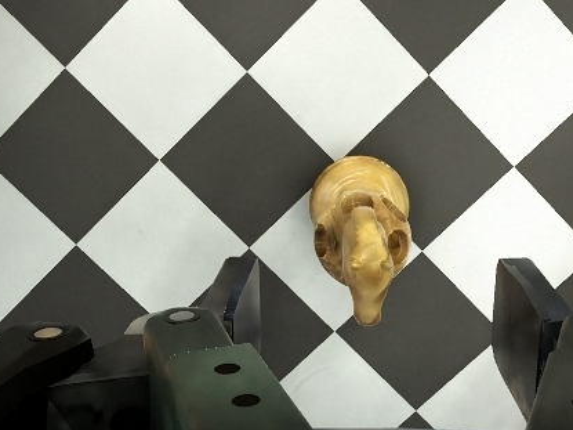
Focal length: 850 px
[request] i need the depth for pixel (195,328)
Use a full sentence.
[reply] Relative to the camera, pixel (195,328) sits at a depth of 12.5 cm.
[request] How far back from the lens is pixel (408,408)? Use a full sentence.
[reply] The distance from the camera to pixel (408,408) is 28.3 cm.
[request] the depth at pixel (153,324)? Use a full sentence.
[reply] The scene depth at pixel (153,324) is 12.8 cm.
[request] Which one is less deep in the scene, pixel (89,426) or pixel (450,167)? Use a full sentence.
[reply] In this photo, of pixel (89,426) and pixel (450,167), the one closer to the camera is pixel (89,426).
